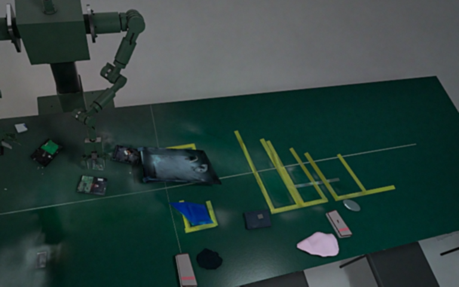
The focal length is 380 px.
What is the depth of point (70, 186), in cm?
214.8
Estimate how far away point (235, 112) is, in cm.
262.3
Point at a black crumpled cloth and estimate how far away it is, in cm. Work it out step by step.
Location: (207, 260)
Opposite edges: (201, 251), (216, 268)
Size in the image = √((216 − 201)² + (268 − 251)²) = 23 px
True size ≈ 12.5 cm
Distance from the camera = focal length × true size ÷ size in the image = 380 × 12.5 ÷ 23 = 206.5 cm
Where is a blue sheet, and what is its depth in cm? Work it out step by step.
Location: (199, 214)
Opposite edges: (190, 202), (192, 224)
Size in the image = √((192 − 190)² + (224 − 202)²) = 22 px
True size ≈ 12.9 cm
Distance from the camera = focal length × true size ÷ size in the image = 380 × 12.9 ÷ 22 = 222.8 cm
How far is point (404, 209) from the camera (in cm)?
251.6
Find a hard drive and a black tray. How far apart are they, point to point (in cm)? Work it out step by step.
Hard drive: pixel (46, 153), depth ≈ 219.0 cm
Black tray: pixel (175, 172), depth ≈ 224.5 cm
Offset in the image plane ≈ 73.8 cm
Depth offset = 224.5 − 219.0 = 5.5 cm
Distance = √(offset in the image plane² + depth offset²) = √(73.8² + 5.5²) = 74.0 cm
